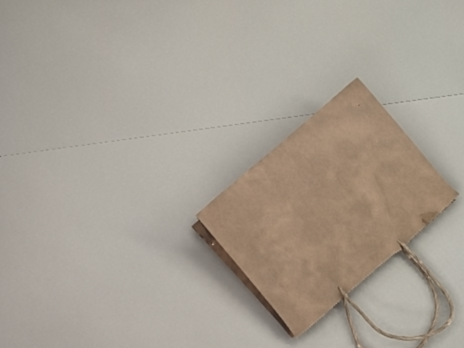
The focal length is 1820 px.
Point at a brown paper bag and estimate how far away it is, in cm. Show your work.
Pixel: (308, 252)
Endpoints: (271, 314), (436, 170)
Span in the image = √((436 - 271)² + (314 - 170)²) = 219 px
Physical span ≈ 20.9 cm
Depth = focal length · physical span / span in the image = 1820 · 20.9 / 219 = 173.7 cm
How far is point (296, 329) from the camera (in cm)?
170.0
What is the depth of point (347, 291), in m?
1.72
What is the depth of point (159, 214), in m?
1.76
